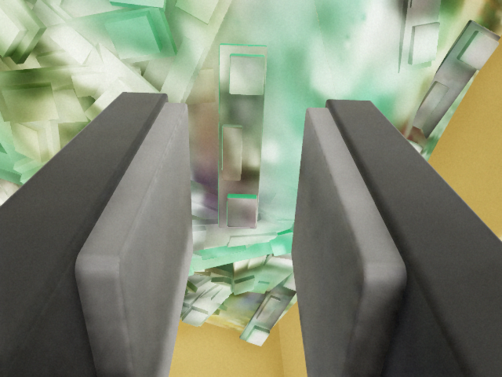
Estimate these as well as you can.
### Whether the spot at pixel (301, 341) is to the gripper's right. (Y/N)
Y

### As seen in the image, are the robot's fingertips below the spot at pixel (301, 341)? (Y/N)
N

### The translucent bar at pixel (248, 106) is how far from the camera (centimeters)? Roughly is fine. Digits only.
8

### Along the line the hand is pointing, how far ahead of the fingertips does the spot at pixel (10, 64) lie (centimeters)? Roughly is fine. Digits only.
2

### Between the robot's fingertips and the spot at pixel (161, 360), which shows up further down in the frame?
the spot at pixel (161, 360)

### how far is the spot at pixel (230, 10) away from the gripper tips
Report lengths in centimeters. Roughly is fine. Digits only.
3

